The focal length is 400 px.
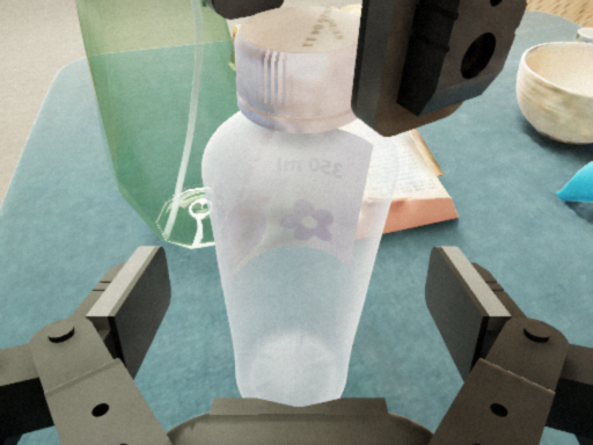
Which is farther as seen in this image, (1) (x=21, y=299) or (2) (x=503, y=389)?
(1) (x=21, y=299)

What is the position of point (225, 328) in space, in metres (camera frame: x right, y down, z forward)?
(-0.041, 0.061, 0.229)

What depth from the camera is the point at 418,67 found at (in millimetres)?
57

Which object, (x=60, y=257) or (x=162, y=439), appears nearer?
(x=162, y=439)

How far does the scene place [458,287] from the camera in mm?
106

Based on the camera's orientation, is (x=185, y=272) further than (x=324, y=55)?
Yes

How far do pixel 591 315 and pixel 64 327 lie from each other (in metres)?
0.269

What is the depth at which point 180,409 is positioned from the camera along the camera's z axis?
0.647 feet

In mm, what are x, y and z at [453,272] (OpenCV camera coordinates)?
(43, 14, 109)

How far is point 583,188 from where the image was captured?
0.912 feet

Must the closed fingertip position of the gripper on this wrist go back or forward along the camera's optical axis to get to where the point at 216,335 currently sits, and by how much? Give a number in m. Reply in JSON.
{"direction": "forward", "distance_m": 0.091}

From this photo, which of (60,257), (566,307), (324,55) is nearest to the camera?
(324,55)

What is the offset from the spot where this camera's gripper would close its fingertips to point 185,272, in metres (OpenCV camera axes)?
(-0.073, 0.019, 0.123)

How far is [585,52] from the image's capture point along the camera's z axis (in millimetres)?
378

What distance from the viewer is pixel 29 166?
1.126ft

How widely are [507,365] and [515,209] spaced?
0.256 metres

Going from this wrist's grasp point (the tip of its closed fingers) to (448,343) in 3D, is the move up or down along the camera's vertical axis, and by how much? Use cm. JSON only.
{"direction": "down", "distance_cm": 2.1}

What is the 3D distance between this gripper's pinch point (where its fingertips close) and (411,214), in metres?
0.162

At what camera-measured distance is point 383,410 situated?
69 millimetres

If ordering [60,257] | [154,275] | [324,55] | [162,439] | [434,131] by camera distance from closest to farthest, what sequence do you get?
[162,439]
[324,55]
[154,275]
[60,257]
[434,131]

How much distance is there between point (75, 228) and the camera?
0.946 feet

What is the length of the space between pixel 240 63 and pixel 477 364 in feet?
0.251

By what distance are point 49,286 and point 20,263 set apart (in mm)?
34

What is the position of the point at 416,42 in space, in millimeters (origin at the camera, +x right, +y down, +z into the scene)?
(17, -25, 56)

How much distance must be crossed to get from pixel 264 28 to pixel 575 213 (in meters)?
0.298

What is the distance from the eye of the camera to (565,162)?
1.107 ft

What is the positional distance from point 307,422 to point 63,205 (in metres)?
0.305
